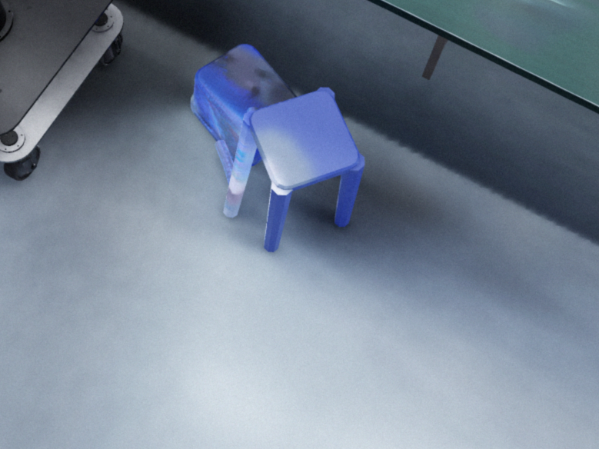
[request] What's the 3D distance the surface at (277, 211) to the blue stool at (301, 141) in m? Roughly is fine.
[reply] 0.2 metres.
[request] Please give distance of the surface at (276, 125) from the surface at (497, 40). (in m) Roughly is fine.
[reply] 0.6 metres.
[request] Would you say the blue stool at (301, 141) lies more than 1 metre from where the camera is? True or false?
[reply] True.
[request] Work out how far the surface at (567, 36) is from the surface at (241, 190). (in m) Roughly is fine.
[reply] 1.0 metres.
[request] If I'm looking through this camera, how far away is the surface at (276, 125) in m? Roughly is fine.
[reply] 2.3 metres.
